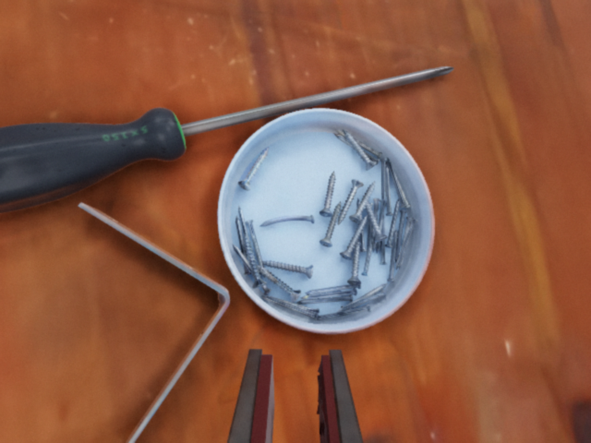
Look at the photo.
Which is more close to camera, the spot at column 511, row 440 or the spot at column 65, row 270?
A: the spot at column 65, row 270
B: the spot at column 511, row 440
A
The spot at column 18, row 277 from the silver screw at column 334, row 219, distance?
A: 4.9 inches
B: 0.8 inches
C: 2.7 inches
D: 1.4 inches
A
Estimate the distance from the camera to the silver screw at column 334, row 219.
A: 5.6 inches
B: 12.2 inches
A
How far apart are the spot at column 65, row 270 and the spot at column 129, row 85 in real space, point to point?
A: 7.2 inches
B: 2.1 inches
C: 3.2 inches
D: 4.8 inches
C
